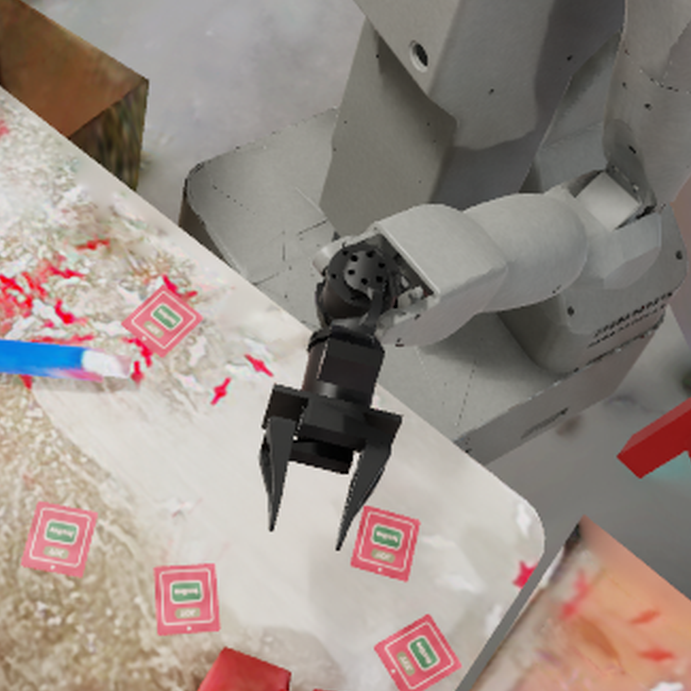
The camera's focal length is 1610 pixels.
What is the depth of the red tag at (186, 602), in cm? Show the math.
Actual size: about 5.4 cm
Opposite edges: (184, 565), (189, 633)
Size in the image = sqrt((189 - 184)^2 + (633 - 565)^2) = 68 px
Depth = focal length * actual size / size in the image = 1610 * 5.4 / 68 = 127.9 cm
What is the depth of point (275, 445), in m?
1.198
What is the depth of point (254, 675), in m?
1.232
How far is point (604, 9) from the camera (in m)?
1.641
